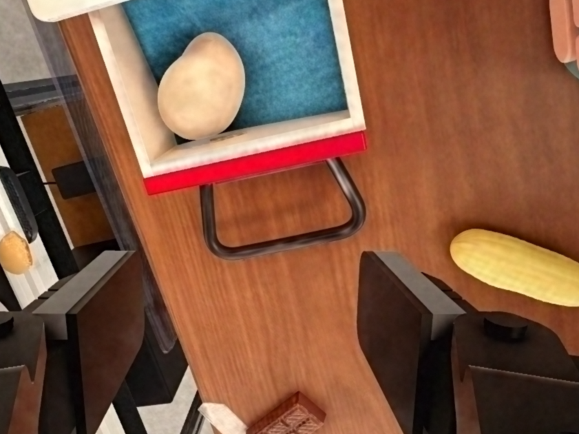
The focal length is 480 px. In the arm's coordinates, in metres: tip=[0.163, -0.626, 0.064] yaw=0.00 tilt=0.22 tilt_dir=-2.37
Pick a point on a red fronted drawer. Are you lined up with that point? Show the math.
Red fronted drawer: at (283, 151)
Where the gripper would land: (295, 158)
Error right in the picture ≈ -0.006 m
Error up in the picture ≈ 0.004 m
Picture right, in the arm's axes = (cos(yaw), sin(yaw)) = (cos(0.00), sin(0.00)) = (1.000, 0.000)
Picture up, in the arm's axes = (-sin(yaw), cos(yaw)) = (0.000, 1.000)
Move = error right · picture right + error up · picture up = -0.006 · (1.000, 0.000) + 0.004 · (0.000, 1.000) = (-0.006, 0.004) m
New position = tip + move = (0.163, -0.626) + (-0.006, 0.004) = (0.157, -0.622) m
Length of the move = √((-0.006)² + 0.004²) = 0.007 m
Lined up (within 0.02 m)? 0.007 < 0.02, so yes
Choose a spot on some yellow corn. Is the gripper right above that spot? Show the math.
Yellow corn: at (537, 277)
Where the gripper would land: (295, 158)
Error right in the picture ≈ 0.141 m
Error up in the picture ≈ -0.079 m
Picture right, in the arm's axes = (cos(yaw), sin(yaw)) = (cos(0.00), sin(0.00)) = (1.000, 0.000)
Picture up, in the arm's axes = (-sin(yaw), cos(yaw)) = (0.000, 1.000)
Move = error right · picture right + error up · picture up = 0.141 · (1.000, 0.000) + (-0.079) · (0.000, 1.000) = (0.141, -0.079) m
New position = tip + move = (0.163, -0.626) + (0.141, -0.079) = (0.304, -0.705) m
Length of the move = √(0.141² + (-0.079)²) = 0.162 m
Lined up (within 0.02 m)? 0.162 ≥ 0.02, so no
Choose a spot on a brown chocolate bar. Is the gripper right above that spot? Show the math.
Brown chocolate bar: at (290, 413)
Where the gripper would land: (295, 158)
Error right in the picture ≈ -0.004 m
Error up in the picture ≈ -0.219 m
Picture right, in the arm's axes = (cos(yaw), sin(yaw)) = (cos(0.00), sin(0.00)) = (1.000, 0.000)
Picture up, in the arm's axes = (-sin(yaw), cos(yaw)) = (0.000, 1.000)
Move = error right · picture right + error up · picture up = -0.004 · (1.000, 0.000) + (-0.219) · (0.000, 1.000) = (-0.004, -0.219) m
New position = tip + move = (0.163, -0.626) + (-0.004, -0.219) = (0.159, -0.845) m
Length of the move = √((-0.004)² + (-0.219)²) = 0.219 m
Lined up (within 0.02 m)? 0.219 ≥ 0.02, so no
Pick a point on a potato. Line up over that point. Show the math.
Potato: at (194, 107)
Where the gripper would land: (295, 158)
Error right in the picture ≈ -0.050 m
Error up in the picture ≈ 0.022 m
Picture right, in the arm's axes = (cos(yaw), sin(yaw)) = (cos(0.00), sin(0.00)) = (1.000, 0.000)
Picture up, in the arm's axes = (-sin(yaw), cos(yaw)) = (0.000, 1.000)
Move = error right · picture right + error up · picture up = -0.050 · (1.000, 0.000) + 0.022 · (0.000, 1.000) = (-0.050, 0.022) m
New position = tip + move = (0.163, -0.626) + (-0.050, 0.022) = (0.113, -0.604) m
Length of the move = √((-0.050)² + 0.022²) = 0.055 m
Lined up to begin with (within 0.02 m)? 0.055 ≥ 0.02, so no
